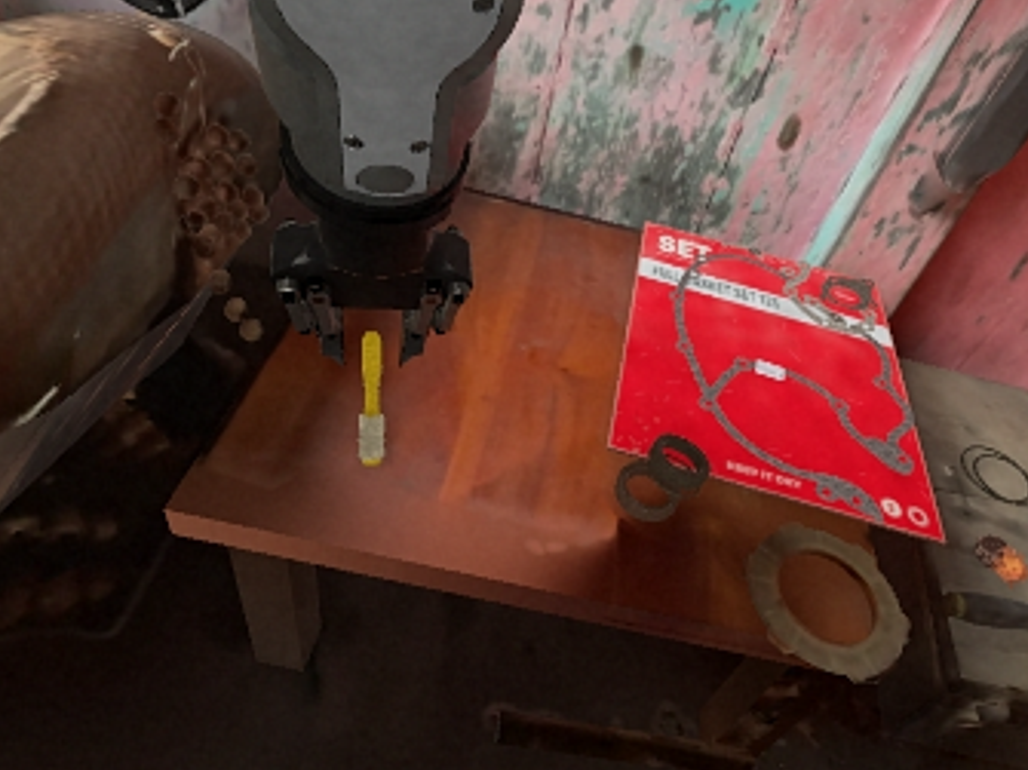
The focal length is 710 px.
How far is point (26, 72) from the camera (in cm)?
35.5
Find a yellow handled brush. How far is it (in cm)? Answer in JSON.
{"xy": [366, 431], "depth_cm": 42.9}
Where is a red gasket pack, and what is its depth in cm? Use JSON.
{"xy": [691, 360], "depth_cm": 54.6}
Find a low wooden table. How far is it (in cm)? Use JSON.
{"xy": [532, 409], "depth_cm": 48.5}
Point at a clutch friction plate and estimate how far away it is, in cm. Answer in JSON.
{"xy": [765, 556], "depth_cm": 42.9}
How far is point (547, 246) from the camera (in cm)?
62.8
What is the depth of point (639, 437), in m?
0.480
